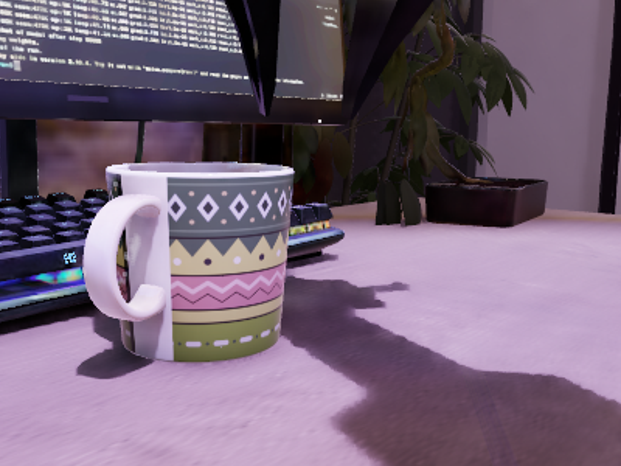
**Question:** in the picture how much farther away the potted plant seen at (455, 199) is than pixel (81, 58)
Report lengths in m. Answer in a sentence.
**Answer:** The depth gap between pixel (81, 58) and the farther potted plant seen at (455, 199) is 0.277 m.

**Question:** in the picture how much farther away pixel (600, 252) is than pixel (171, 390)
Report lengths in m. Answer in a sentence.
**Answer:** The depth gap between pixel (171, 390) and the farther pixel (600, 252) is 0.305 m.

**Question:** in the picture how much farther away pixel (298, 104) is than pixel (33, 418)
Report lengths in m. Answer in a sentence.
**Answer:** The depth gap between pixel (33, 418) and the farther pixel (298, 104) is 0.344 m.

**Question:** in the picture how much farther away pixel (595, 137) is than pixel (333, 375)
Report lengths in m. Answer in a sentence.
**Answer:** The depth gap between pixel (333, 375) and the farther pixel (595, 137) is 1.724 m.

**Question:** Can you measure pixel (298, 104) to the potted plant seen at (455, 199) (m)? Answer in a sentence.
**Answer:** Between pixel (298, 104) and the potted plant seen at (455, 199), the distance is 0.211 m.

